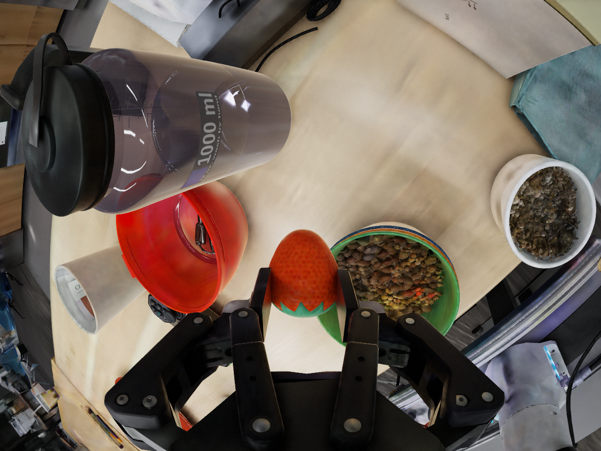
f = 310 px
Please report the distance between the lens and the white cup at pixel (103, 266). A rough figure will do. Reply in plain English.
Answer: As far as I can tell, the white cup at pixel (103, 266) is 34cm from the camera.
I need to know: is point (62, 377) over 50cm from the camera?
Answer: Yep
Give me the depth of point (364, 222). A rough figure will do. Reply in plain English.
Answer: Point (364, 222) sits 28cm from the camera.
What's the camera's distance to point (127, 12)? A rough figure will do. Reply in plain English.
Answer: From the lens, point (127, 12) is about 29cm away.
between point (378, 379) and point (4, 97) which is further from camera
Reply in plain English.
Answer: Measured from the camera, the farther of point (378, 379) and point (4, 97) is point (378, 379).
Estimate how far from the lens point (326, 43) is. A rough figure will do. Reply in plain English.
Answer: From where the picture was taken, point (326, 43) is about 24cm away.
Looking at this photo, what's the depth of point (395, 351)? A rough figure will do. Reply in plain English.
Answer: From the lens, point (395, 351) is about 12cm away.
